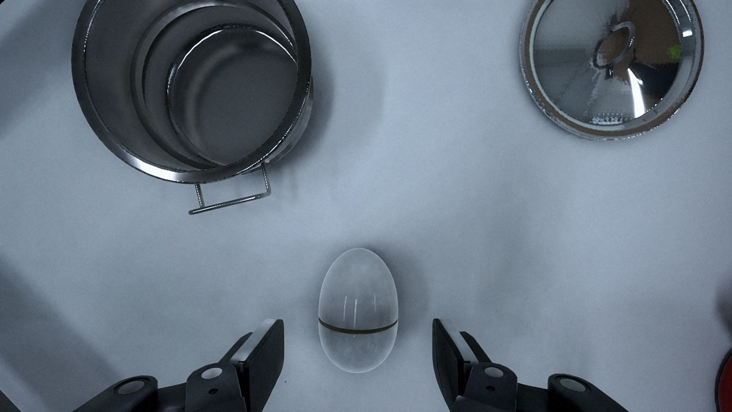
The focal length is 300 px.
Are the camera and pixel (625,230) separated by more than 10 inches? Reply YES or NO.
=> NO
Give me the depth of pixel (607,325). Round it.
=> Roughly 7 inches.
If I'm looking through this camera, how far away is pixel (200,141)? Round it.
=> Its depth is about 7 inches.
Judging from the image, how far is pixel (368,0) from pixel (374,161)? Round it.
=> My estimate is 4 inches.
Estimate depth: pixel (713,154). Round it.
=> 7 inches or so.
